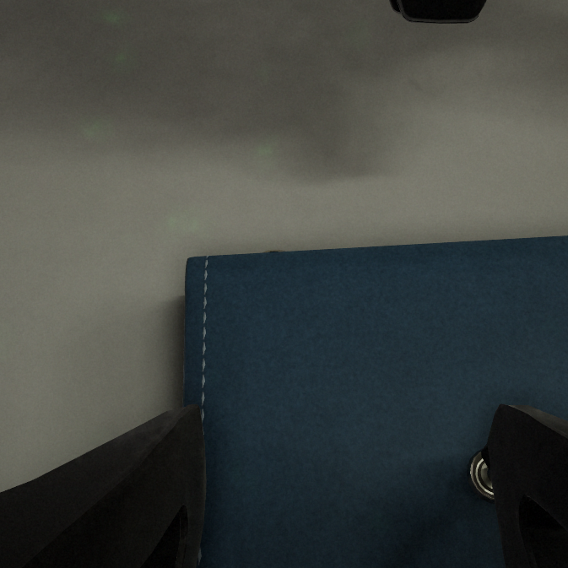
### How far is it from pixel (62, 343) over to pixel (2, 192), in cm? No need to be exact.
About 5cm.

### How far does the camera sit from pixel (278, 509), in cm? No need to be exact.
About 10cm.

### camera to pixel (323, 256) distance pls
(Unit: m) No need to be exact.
About 0.13m.

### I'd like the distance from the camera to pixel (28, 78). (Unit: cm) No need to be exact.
About 18cm.

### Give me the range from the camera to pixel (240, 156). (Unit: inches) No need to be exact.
About 6in.

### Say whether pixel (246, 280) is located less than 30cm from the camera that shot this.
Yes.

